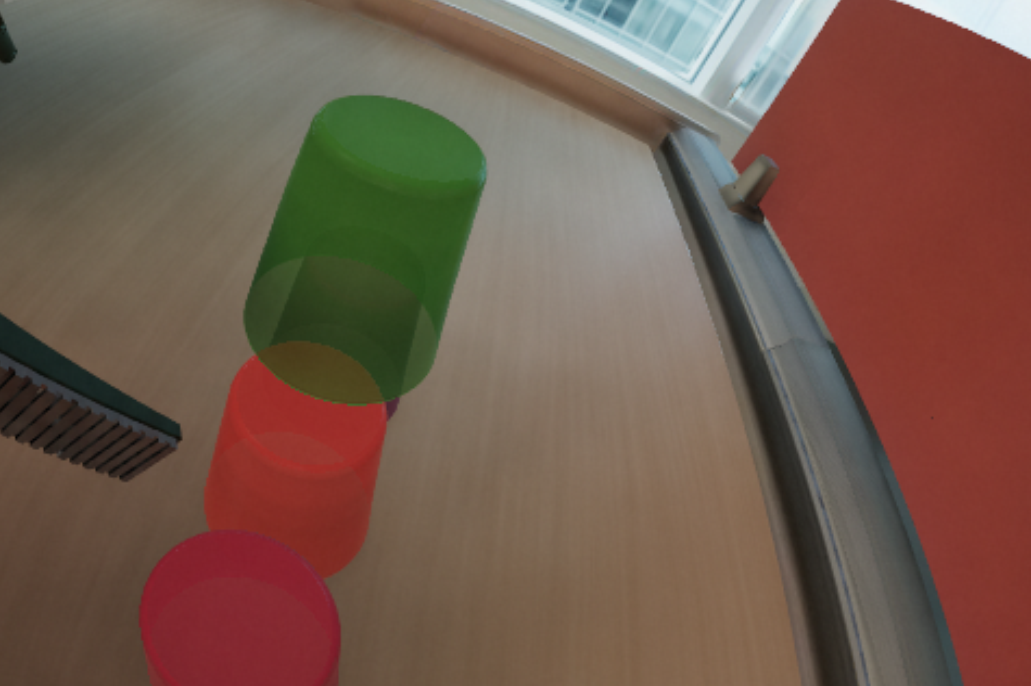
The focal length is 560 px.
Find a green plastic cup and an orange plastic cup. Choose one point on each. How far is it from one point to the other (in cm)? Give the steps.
Green plastic cup: pixel (372, 298), depth ≈ 15.7 cm
Orange plastic cup: pixel (307, 463), depth ≈ 15.9 cm
Gap in the image plane ≈ 5.6 cm
Depth gap = 15.9 − 15.7 = 0.2 cm
Distance = √(gap in the image plane² + depth gap²) = √(5.6² + 0.2²) = 5.6 cm
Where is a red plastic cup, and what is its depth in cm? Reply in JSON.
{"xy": [250, 619], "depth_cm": 11.7}
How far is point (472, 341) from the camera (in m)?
0.35
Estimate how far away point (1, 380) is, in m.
0.07
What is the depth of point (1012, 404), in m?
0.25
